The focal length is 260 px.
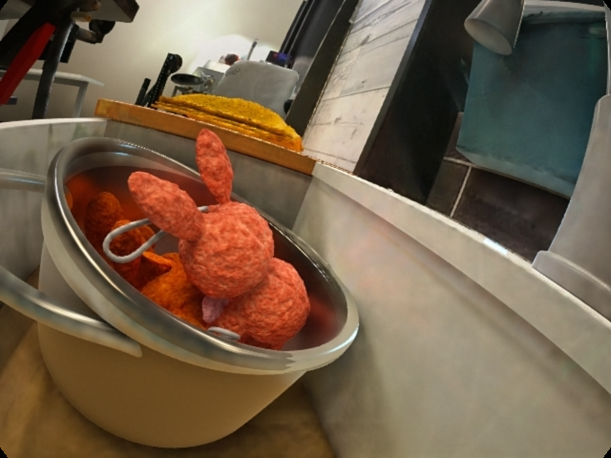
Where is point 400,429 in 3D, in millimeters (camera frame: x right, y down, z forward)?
(31, 66, 63)

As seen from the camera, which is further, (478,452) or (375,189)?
(375,189)

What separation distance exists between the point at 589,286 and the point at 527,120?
0.12 metres

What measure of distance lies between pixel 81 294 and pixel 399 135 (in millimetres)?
212

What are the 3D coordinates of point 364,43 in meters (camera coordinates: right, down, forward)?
(0.102, -0.323, 0.362)

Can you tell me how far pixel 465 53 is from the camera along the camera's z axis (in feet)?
0.58

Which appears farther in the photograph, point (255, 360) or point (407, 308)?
point (407, 308)

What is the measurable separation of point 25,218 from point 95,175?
41mm

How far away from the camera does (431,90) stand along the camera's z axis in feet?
0.59

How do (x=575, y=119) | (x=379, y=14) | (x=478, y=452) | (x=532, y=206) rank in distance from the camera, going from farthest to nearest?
(x=379, y=14) → (x=532, y=206) → (x=575, y=119) → (x=478, y=452)

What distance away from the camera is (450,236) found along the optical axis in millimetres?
68

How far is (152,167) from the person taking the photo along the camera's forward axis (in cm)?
11.6

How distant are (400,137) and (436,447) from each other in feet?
0.66

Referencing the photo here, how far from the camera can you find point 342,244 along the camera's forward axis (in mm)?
126

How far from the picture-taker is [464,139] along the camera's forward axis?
0.15m

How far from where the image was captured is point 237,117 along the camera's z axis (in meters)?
0.24

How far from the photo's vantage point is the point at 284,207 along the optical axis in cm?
18.5
